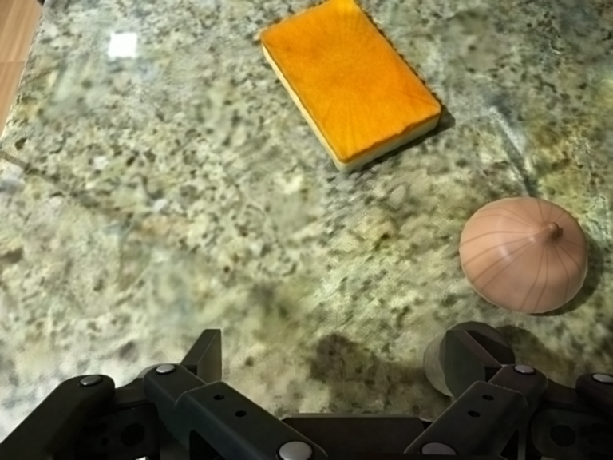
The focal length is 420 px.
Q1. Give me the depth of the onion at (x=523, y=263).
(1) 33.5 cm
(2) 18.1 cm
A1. 2

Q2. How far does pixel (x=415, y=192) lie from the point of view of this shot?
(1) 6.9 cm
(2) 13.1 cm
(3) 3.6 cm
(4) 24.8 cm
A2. 4

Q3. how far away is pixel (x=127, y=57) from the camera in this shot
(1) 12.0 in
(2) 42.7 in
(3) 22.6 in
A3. 1

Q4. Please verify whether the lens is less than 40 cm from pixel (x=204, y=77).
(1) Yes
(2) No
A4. 1

